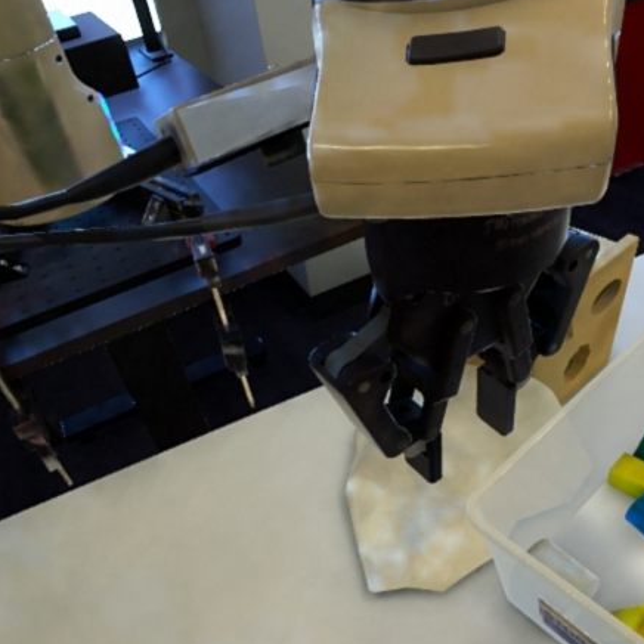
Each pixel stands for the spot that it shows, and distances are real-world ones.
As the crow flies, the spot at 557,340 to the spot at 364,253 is 165 centimetres.
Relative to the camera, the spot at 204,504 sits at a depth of 54 centimetres.
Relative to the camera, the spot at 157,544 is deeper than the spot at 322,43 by 36 centimetres.
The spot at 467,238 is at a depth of 19 centimetres.
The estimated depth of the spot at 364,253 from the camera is 192 centimetres.
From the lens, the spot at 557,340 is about 29 centimetres away.
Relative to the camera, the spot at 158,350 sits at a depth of 66 centimetres.
